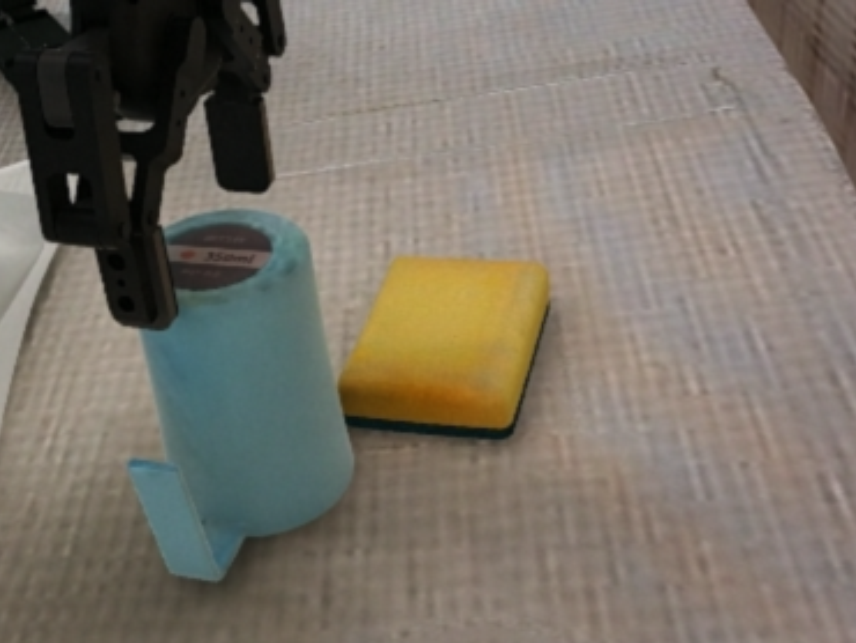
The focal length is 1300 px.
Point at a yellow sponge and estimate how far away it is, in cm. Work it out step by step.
Position in the image: (449, 334)
Edge pixels: (359, 339), (536, 352)
Size in the image = √((536 - 359)² + (352 - 339)²) = 177 px
True size ≈ 7.6 cm
Depth = focal length × true size / size in the image = 1300 × 7.6 / 177 = 55.8 cm
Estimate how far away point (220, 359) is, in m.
0.456
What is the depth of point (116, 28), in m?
0.378
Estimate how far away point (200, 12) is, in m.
0.417
